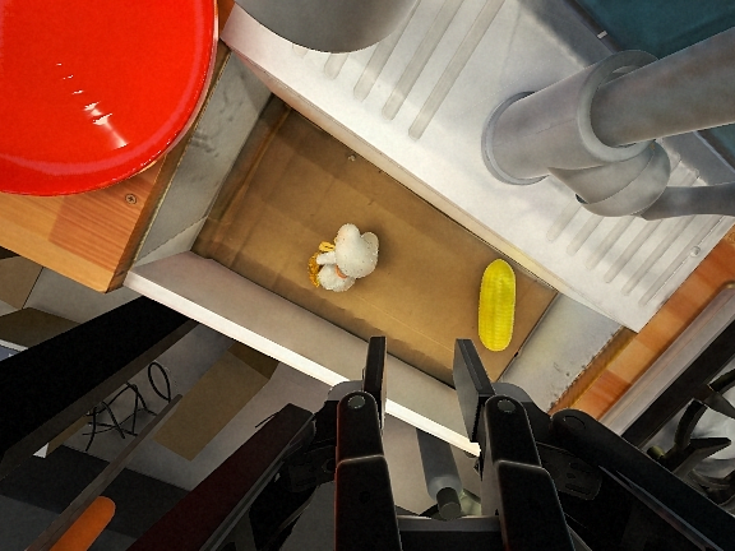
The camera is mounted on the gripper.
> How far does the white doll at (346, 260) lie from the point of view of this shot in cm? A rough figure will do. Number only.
24
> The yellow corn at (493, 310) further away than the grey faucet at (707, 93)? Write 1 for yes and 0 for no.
1
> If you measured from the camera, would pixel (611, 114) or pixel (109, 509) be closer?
pixel (611, 114)
